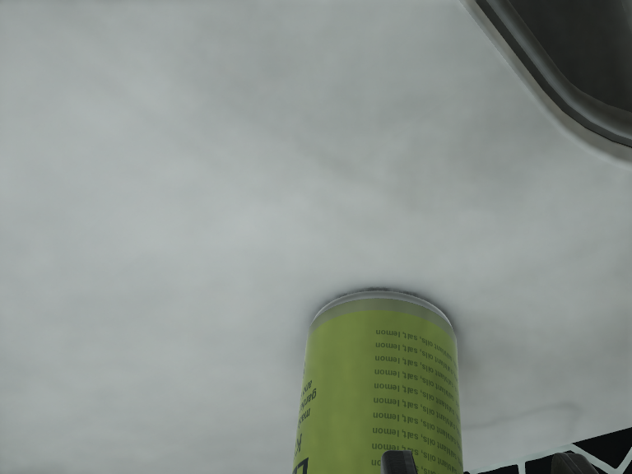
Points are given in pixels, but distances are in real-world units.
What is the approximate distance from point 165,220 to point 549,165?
0.15 m

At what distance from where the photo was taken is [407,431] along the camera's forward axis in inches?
10.96

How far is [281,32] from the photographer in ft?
0.77

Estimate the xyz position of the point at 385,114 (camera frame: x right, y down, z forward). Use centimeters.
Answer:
(2.4, -4.2, 25.6)

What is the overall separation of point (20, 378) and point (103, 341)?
0.228 feet

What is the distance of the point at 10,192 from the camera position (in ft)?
0.98

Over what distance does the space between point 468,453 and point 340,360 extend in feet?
0.55

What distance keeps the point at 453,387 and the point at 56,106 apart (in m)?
0.19

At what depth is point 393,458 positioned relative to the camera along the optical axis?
0.15 metres

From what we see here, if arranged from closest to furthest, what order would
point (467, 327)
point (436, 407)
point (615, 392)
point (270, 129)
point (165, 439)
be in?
1. point (270, 129)
2. point (436, 407)
3. point (467, 327)
4. point (615, 392)
5. point (165, 439)

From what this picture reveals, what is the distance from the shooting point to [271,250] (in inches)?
12.33

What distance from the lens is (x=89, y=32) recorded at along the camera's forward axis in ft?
0.79

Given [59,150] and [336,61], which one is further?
[59,150]

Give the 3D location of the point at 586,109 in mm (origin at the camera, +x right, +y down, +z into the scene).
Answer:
(95, -45, 262)

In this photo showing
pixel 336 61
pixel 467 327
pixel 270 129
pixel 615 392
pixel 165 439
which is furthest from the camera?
pixel 165 439

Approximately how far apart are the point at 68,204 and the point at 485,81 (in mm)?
170

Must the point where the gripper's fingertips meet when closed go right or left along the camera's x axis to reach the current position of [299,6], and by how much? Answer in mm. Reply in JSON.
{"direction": "left", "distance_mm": 40}

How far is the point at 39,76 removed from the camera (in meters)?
0.26

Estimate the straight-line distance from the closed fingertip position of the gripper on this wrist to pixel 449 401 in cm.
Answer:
14.1

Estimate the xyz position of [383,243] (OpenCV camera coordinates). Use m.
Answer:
(0.028, 0.003, 0.304)

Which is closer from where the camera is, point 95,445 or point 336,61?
point 336,61

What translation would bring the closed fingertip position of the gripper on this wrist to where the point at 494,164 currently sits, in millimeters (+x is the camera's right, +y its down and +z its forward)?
(29, -83, 108)

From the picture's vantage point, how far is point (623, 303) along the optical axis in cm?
32.0

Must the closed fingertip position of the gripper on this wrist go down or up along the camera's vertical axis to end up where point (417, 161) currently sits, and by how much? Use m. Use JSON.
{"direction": "up", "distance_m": 0.084}

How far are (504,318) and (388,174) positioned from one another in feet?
0.33

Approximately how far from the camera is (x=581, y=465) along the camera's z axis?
153 mm

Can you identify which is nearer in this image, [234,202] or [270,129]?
[270,129]
